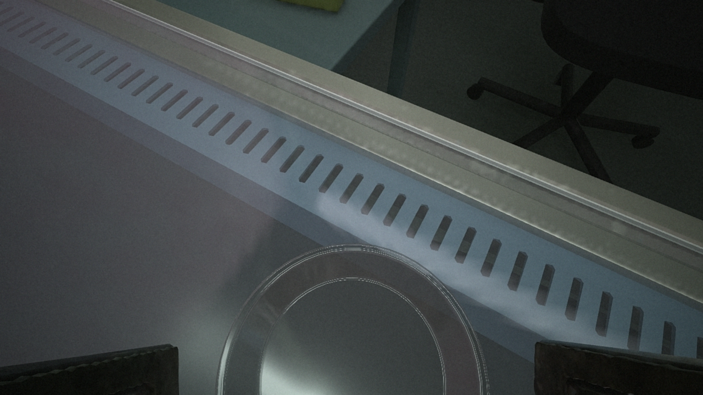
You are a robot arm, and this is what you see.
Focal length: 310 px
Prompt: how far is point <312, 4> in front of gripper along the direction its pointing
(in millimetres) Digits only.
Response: 307

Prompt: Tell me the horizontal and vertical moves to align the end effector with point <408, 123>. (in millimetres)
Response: right by 27 / up by 83

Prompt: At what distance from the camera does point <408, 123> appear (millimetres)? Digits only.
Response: 158

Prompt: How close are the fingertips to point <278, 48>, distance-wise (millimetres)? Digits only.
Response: 356

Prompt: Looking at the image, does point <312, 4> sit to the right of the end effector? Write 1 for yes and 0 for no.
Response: 0

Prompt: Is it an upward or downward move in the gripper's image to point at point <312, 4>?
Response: up

